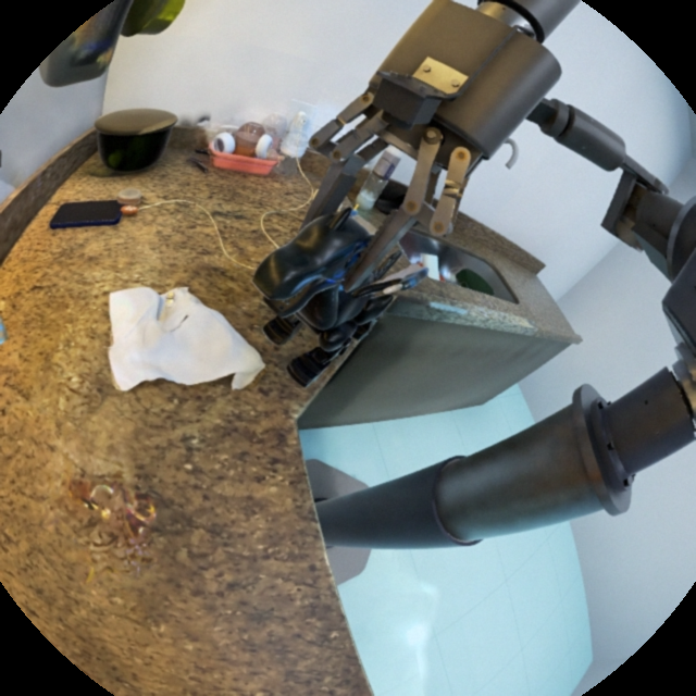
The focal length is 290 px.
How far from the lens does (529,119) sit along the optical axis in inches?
12.32

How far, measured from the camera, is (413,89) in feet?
0.281

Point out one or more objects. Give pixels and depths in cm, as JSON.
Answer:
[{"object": "pink plastic basket", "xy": [251, 166], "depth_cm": 59.7}, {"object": "dark blue smartphone", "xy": [102, 218], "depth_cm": 33.0}, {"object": "crumpled white paper", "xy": [145, 325], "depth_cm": 27.5}]

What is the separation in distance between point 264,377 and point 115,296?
219 mm

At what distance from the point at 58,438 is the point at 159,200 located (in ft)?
1.506

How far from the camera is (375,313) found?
307 mm

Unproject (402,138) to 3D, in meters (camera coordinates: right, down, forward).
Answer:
(0.031, -0.120, 0.133)

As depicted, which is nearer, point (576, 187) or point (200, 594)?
point (200, 594)

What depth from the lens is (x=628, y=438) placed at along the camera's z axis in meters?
0.201

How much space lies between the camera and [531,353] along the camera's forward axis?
48.11 inches

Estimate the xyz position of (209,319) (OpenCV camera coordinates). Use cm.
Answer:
(-16.3, -3.4, 31.1)

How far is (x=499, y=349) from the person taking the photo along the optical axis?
1032 mm

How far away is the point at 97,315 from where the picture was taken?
10.53 inches

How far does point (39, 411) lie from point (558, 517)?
0.621 m

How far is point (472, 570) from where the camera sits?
1.123m

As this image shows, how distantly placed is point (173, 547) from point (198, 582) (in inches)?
1.59

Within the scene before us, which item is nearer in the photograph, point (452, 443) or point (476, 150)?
point (476, 150)

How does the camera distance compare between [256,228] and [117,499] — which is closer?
[117,499]
